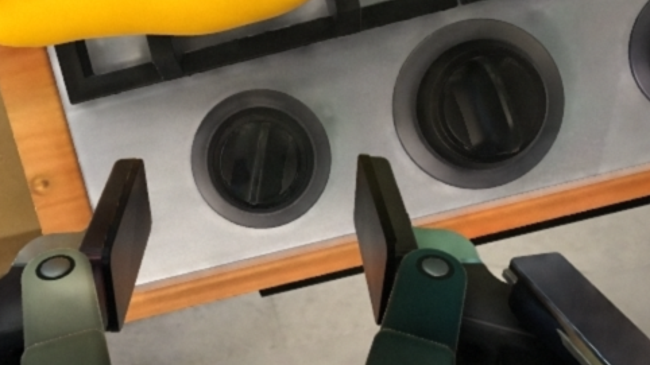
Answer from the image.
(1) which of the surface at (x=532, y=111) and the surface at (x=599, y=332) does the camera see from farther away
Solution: The surface at (x=532, y=111)
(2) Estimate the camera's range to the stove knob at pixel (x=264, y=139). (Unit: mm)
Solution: About 188 millimetres
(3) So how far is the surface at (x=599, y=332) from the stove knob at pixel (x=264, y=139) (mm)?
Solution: About 118 millimetres
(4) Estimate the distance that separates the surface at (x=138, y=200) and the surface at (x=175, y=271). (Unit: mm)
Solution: About 84 millimetres
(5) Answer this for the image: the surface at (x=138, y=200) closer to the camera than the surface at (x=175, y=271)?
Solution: Yes
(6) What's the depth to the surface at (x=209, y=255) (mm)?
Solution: About 214 millimetres
